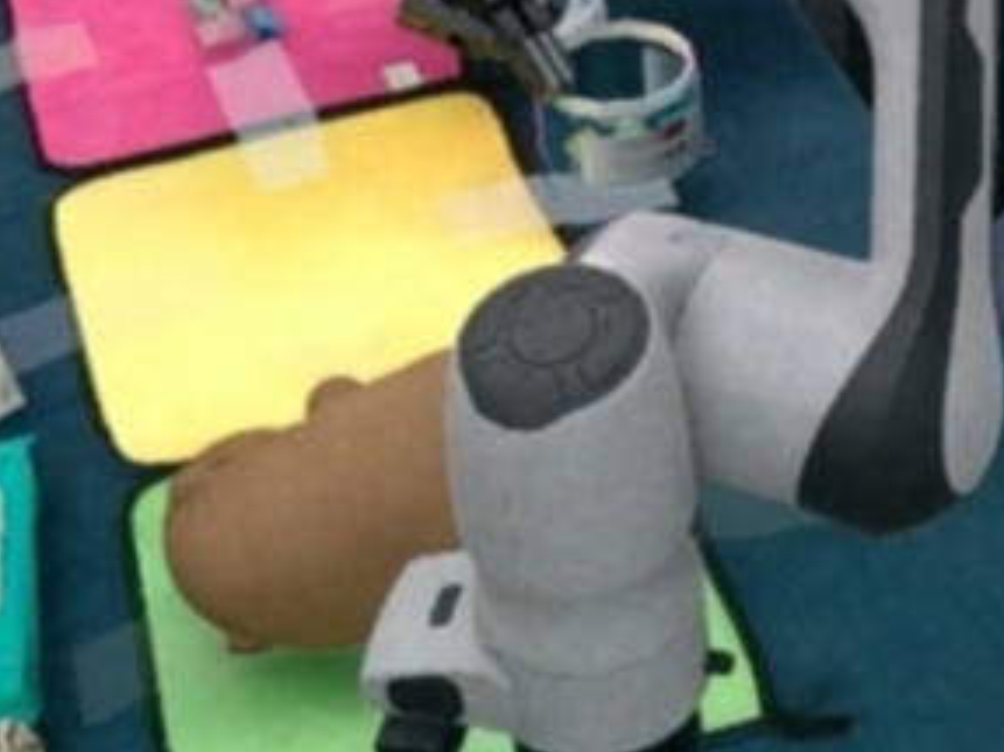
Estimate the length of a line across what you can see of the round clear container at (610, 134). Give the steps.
Physical span ≈ 10.0 cm
Edges: (535, 111), (699, 98)
Apparent span = √((699 − 535)² + (111 − 98)²) = 165 px
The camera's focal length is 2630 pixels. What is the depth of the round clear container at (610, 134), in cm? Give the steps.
Depth = focal length × physical span / apparent span = 2630 × 10.0 / 165 = 159.4 cm
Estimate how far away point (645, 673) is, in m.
0.970
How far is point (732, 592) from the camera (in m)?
1.375
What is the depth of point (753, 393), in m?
0.969
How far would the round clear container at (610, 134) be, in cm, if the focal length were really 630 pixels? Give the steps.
Depth = focal length × physical span / apparent span = 630 × 10.0 / 165 = 38.2 cm
